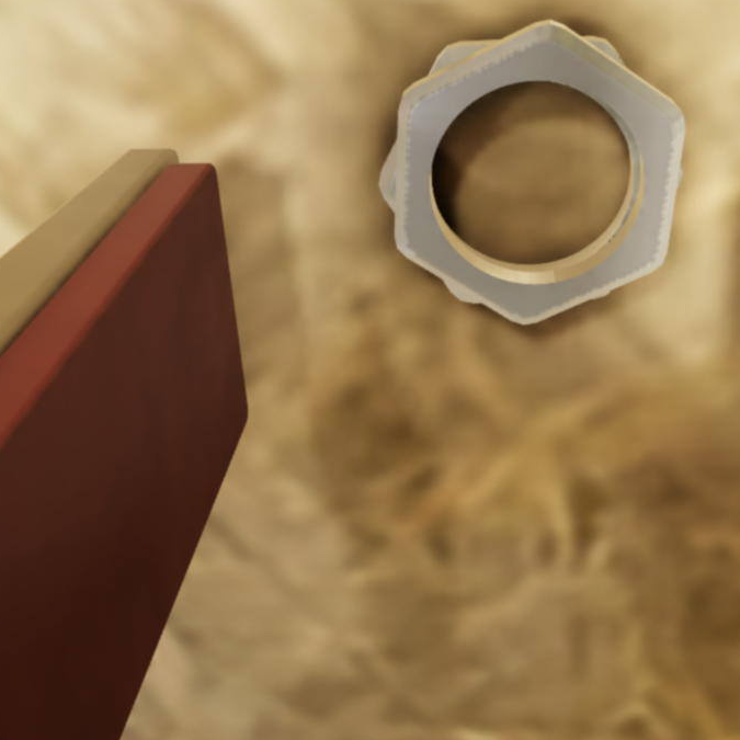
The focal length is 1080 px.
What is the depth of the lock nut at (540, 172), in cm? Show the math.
Actual span ≈ 2.8 cm
Edges: (396, 244), (677, 105)
Span in pixels = √((677 − 396)² + (244 − 105)²) = 313 px
Depth = focal length × actual span ÷ span in pixels = 1080 × 2.8 ÷ 313 = 9.7 cm
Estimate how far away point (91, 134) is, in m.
0.105
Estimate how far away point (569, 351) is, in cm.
11.5
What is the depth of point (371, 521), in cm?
12.4
